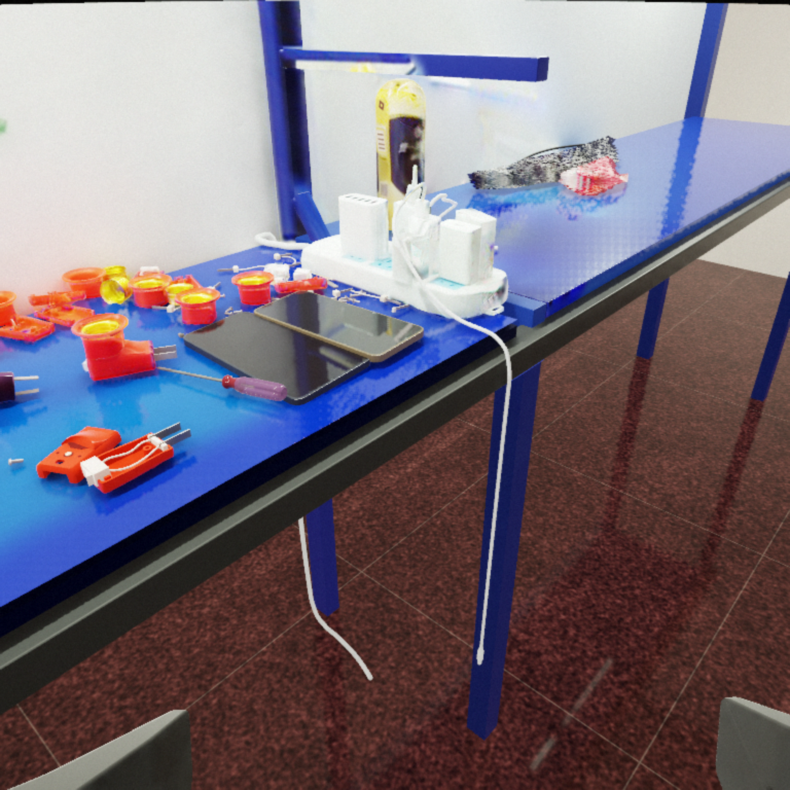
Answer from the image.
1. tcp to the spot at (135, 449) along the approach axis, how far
Approximately 34.1 cm.
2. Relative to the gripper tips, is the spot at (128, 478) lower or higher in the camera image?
In the camera image, the spot at (128, 478) appears higher than the gripper tips.
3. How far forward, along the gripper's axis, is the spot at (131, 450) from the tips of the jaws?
33.9 cm along the approach axis.
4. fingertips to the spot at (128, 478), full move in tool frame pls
The TCP reaches the spot at (128, 478) after a tool-frame translation of 18.3 cm left, 4.6 cm down and 31.7 cm forward.
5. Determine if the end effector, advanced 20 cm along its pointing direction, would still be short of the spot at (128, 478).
Yes
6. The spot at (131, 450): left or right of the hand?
Left, that's it.
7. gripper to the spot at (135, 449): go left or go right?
Left, judging by the image.
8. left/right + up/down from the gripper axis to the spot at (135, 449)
Move the gripper 18.6 cm left and 3.2 cm down.
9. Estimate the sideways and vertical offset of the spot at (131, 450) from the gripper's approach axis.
Aligning the claw with the spot at (131, 450) in the gripper frame takes 18.8 cm left and 3.2 cm down.
